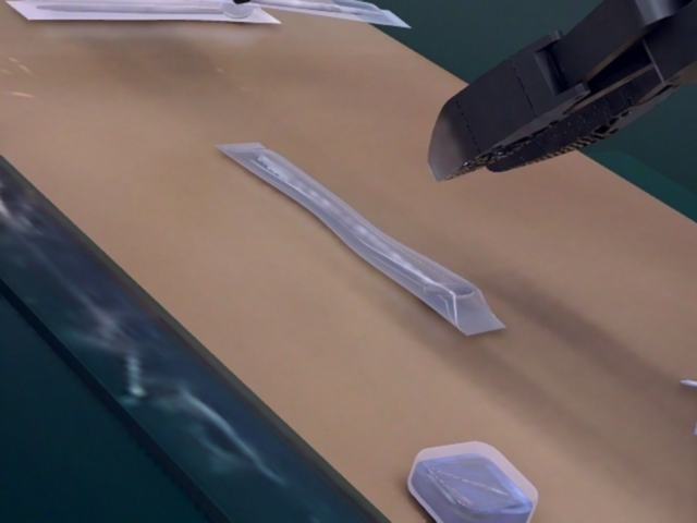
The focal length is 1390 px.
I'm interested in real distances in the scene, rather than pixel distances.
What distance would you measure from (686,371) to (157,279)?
0.241 meters

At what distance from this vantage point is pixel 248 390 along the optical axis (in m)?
0.509

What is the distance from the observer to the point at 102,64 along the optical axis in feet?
2.516

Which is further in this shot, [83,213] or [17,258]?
[83,213]

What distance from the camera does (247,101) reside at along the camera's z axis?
777mm

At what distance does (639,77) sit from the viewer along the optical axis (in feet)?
1.865

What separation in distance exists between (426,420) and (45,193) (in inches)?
7.99

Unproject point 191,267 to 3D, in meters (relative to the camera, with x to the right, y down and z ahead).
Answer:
(-0.066, 0.003, 0.583)

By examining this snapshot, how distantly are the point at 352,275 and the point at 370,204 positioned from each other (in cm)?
8.5

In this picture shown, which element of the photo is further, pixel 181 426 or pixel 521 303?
pixel 521 303

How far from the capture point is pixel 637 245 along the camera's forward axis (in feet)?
2.439

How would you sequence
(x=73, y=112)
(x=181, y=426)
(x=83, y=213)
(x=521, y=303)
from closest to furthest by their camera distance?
(x=181, y=426) < (x=83, y=213) < (x=521, y=303) < (x=73, y=112)

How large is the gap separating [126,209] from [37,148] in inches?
2.50

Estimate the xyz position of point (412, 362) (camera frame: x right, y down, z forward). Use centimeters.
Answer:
(2.6, 4.1, 56.2)

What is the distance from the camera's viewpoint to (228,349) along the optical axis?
1.746 feet

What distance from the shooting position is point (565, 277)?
0.680 m

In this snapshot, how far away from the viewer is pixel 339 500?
463 mm

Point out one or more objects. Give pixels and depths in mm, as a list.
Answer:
- wrapped dental mirror (423, 276): 615 mm
